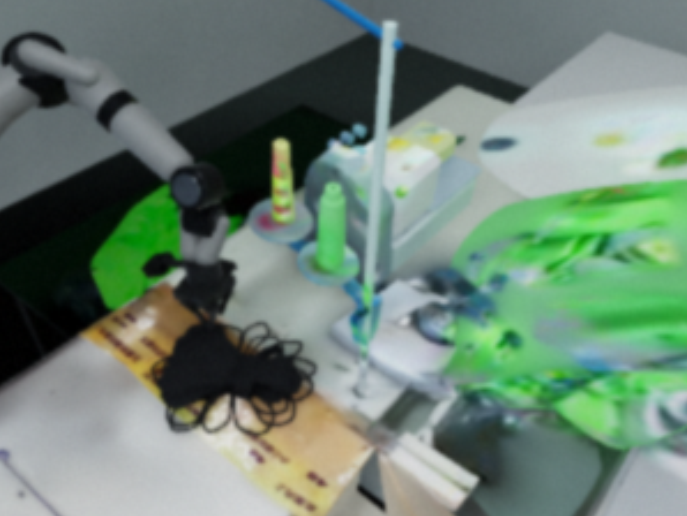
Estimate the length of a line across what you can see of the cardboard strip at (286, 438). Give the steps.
Physical span ≈ 18.2 cm
Edge pixels: (253, 479), (322, 396)
Span in the image = sqrt((322 - 253)^2 + (479 - 396)^2) = 108 px
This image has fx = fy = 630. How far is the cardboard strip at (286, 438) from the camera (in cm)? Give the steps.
Depth = focal length * physical span / span in the image = 630 * 18.2 / 108 = 106.2 cm
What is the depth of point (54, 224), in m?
2.490
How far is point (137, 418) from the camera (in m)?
1.020
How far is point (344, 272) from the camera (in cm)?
99.8
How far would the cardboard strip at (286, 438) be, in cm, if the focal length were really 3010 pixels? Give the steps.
Depth = focal length * physical span / span in the image = 3010 * 18.2 / 108 = 507.2 cm
